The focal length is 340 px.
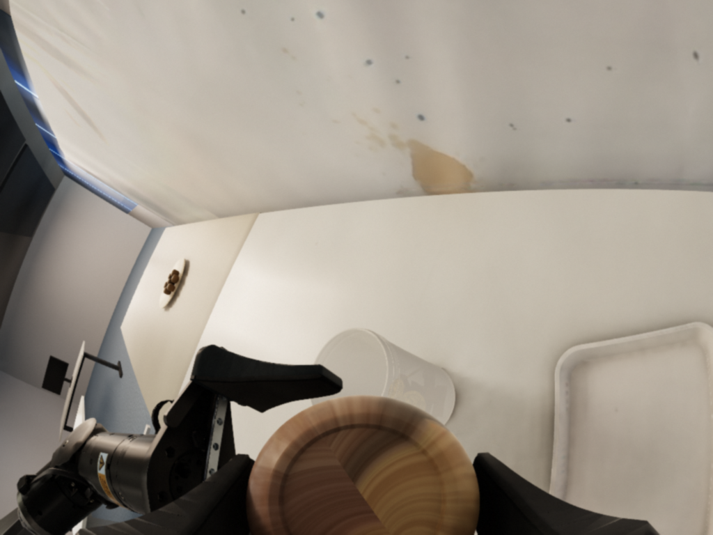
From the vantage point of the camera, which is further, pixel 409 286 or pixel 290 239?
pixel 290 239

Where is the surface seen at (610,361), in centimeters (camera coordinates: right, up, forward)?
(24.9, -9.3, 26.0)

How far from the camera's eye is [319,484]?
7.5 centimetres

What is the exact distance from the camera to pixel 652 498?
16.7 centimetres

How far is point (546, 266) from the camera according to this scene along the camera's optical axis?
355 millimetres

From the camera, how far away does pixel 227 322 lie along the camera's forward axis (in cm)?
80.7

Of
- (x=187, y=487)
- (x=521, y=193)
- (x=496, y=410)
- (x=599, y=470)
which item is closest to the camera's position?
(x=187, y=487)

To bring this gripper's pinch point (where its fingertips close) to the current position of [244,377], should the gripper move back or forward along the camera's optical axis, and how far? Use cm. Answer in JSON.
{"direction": "forward", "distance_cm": 5.2}

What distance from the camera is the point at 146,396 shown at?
40.27 inches

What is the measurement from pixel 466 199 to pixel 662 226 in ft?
0.93

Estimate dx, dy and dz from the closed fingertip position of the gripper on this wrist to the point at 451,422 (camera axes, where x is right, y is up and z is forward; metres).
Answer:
(0.105, -0.102, 0.246)

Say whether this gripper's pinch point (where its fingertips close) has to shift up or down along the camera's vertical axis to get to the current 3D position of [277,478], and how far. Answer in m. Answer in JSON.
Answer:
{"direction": "up", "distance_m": 0.019}

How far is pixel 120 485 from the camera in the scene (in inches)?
5.30

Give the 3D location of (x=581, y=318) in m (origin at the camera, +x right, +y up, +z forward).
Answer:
(0.238, -0.054, 0.303)

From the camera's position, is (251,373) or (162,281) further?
(162,281)

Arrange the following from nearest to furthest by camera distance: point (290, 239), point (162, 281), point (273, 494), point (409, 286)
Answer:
point (273, 494), point (409, 286), point (290, 239), point (162, 281)

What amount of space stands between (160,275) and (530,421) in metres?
1.76

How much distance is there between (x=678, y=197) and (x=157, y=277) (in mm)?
1967

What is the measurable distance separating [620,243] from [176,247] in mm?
1755

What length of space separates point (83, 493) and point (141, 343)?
140.9cm

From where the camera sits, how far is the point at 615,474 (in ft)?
0.67

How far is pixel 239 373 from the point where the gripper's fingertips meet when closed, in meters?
0.08

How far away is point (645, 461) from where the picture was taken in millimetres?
191

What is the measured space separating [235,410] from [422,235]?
500mm

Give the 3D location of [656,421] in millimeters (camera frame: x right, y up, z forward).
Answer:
(274, -141, 201)

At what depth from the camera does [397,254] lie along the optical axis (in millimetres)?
528
